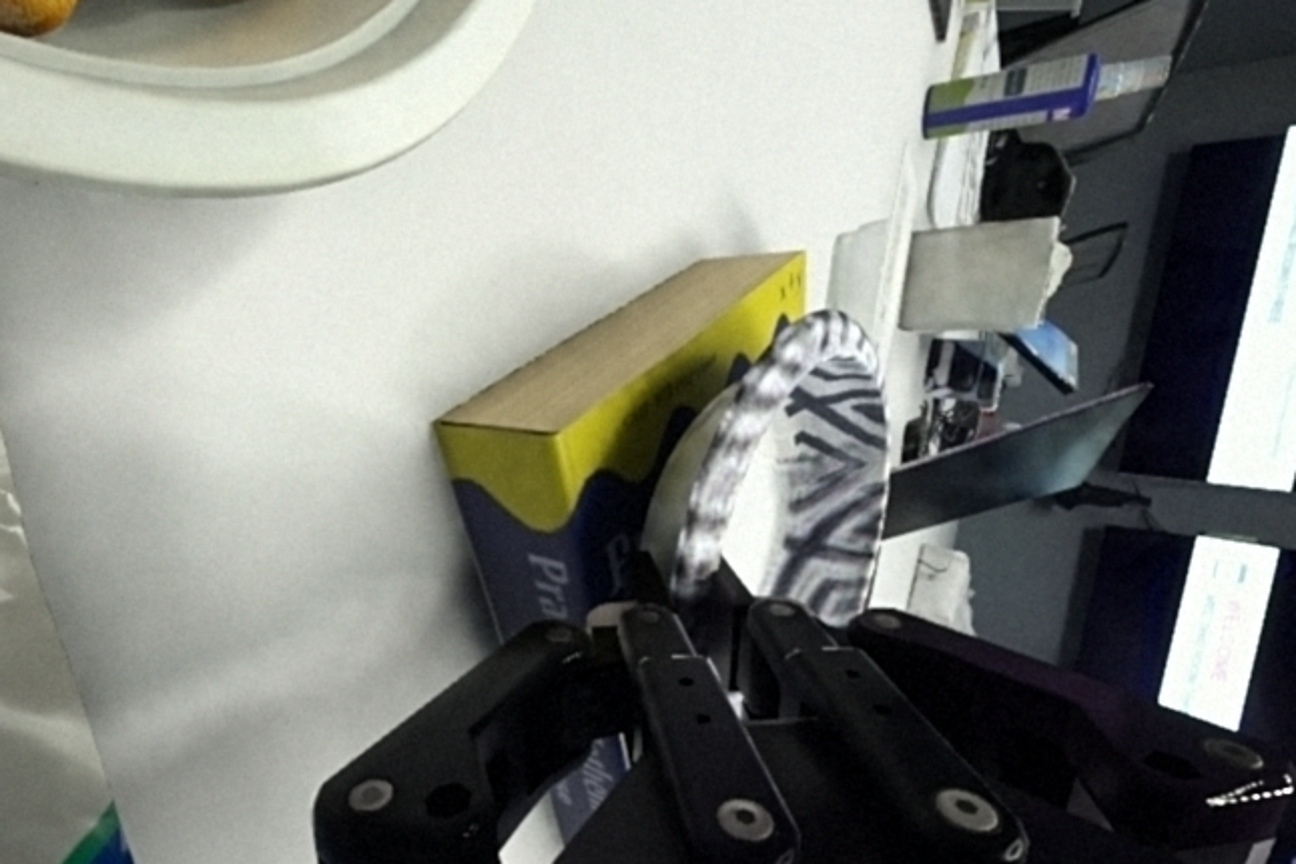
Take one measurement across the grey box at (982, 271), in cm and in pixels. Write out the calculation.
Actual span ≈ 11.2 cm
Edge pixels: (980, 224), (986, 330)
Apparent span = √((986 - 980)² + (330 - 224)²) = 106 px
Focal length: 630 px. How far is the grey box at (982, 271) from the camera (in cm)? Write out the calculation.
Distance from the camera = focal length × actual span / apparent span = 630 × 11.2 / 106 = 66.6 cm
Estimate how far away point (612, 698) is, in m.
0.119
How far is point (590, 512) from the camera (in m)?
0.166
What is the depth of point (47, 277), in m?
0.100
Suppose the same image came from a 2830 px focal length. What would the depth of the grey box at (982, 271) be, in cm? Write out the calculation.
Distance from the camera = focal length × actual span / apparent span = 2830 × 11.2 / 106 = 299.0 cm
